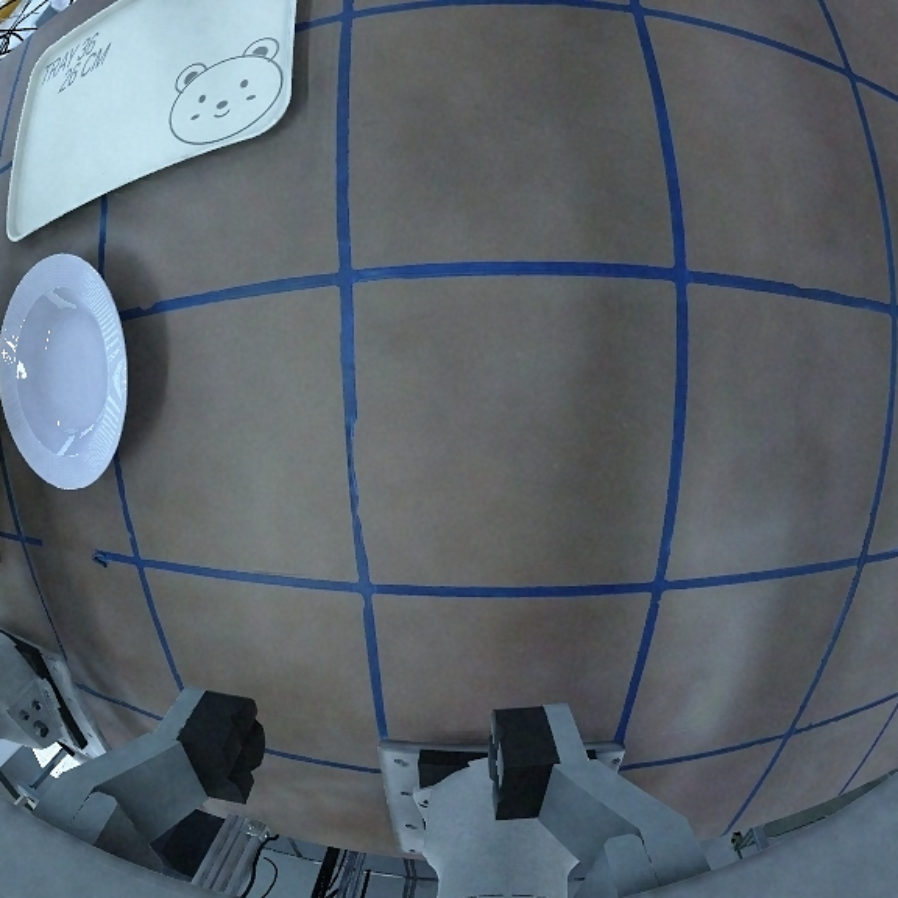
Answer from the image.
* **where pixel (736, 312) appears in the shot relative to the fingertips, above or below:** Above.
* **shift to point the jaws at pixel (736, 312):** 23.5 cm right / 11.3 cm up.
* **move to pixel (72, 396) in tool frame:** 34.0 cm left / 5.0 cm up / 28.4 cm forward.
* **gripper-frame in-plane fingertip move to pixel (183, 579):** 22.8 cm left / 13.0 cm down.
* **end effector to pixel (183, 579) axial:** 28.1 cm.
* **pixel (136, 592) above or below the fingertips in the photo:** Above.
